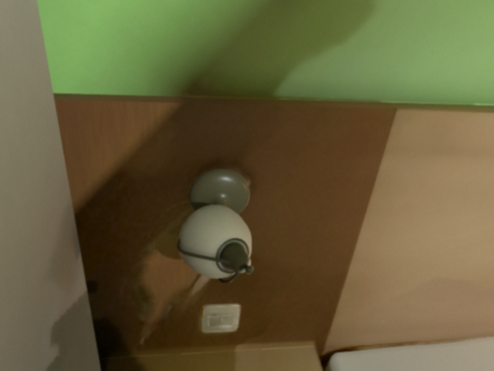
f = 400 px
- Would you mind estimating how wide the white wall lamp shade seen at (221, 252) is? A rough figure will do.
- 0.11 m.
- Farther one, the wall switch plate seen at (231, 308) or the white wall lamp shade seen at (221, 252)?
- The wall switch plate.
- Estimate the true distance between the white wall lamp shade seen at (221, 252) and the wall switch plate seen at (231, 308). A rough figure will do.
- 0.35 m.
